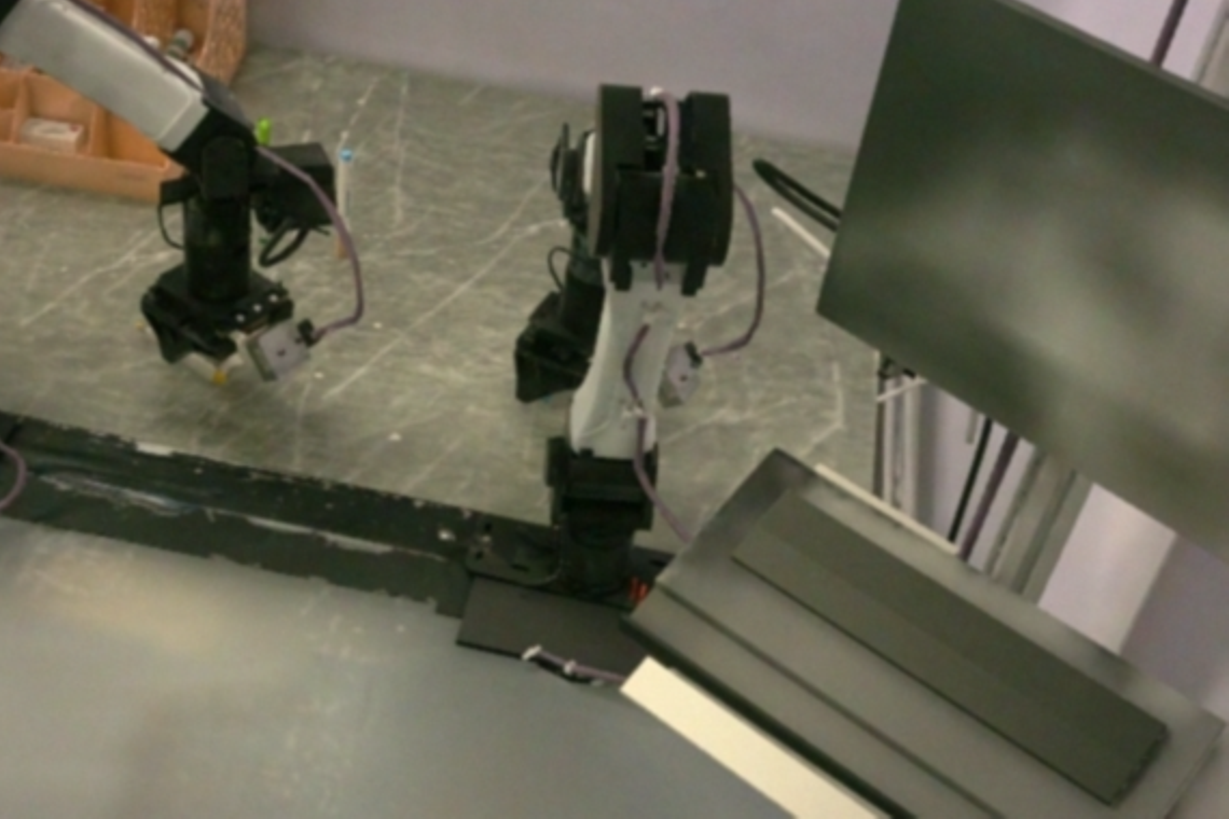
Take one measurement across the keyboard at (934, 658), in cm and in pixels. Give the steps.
Physical span ≈ 13.6 cm
Endpoints: (862, 778), (986, 575)
Span in the image = √((986 − 862)² + (778 − 575)²) = 238 px
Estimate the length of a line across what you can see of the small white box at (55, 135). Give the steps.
Physical span ≈ 6.2 cm
Endpoints: (22, 129), (82, 140)
Span in the image = √((82 − 22)² + (140 − 129)²) = 61 px
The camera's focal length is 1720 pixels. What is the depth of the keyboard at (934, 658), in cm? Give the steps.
Depth = focal length × physical span ÷ span in the image = 1720 × 13.6 ÷ 238 = 98.3 cm
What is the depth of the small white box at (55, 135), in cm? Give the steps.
Depth = focal length × physical span ÷ span in the image = 1720 × 6.2 ÷ 61 = 174.8 cm
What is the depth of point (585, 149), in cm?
138.7
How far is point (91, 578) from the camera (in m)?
1.375
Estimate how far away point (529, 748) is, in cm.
129.7
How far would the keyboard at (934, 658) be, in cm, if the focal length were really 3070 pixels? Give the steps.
Depth = focal length × physical span ÷ span in the image = 3070 × 13.6 ÷ 238 = 175.4 cm
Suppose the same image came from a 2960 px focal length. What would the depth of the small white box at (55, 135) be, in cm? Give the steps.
Depth = focal length × physical span ÷ span in the image = 2960 × 6.2 ÷ 61 = 300.9 cm
